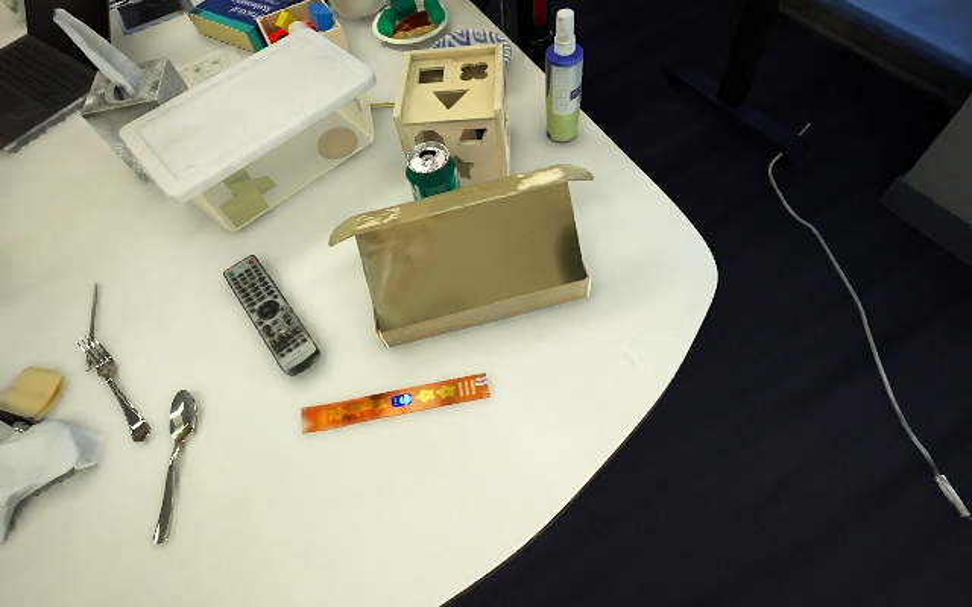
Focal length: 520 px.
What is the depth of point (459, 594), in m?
0.501
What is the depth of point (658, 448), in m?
1.278
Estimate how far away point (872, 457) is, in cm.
121.6
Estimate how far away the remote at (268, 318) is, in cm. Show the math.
Physical size ≈ 5.1 cm
Edge pixels: (255, 327), (290, 304)
Apparent size = sqrt((290 - 255)^2 + (327 - 304)^2) = 42 px
Depth = focal length * physical size / apparent size = 520 * 5.1 / 42 = 63.1 cm
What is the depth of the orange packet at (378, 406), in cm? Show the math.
Physical size ≈ 21.9 cm
Edge pixels: (302, 421), (487, 385)
Apparent size = sqrt((487 - 302)^2 + (421 - 385)^2) = 188 px
Depth = focal length * physical size / apparent size = 520 * 21.9 / 188 = 60.6 cm
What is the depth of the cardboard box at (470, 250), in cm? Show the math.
Physical size ≈ 16.6 cm
Edge pixels: (455, 189), (489, 323)
Apparent size = sqrt((489 - 455)^2 + (323 - 189)^2) = 138 px
Depth = focal length * physical size / apparent size = 520 * 16.6 / 138 = 62.6 cm
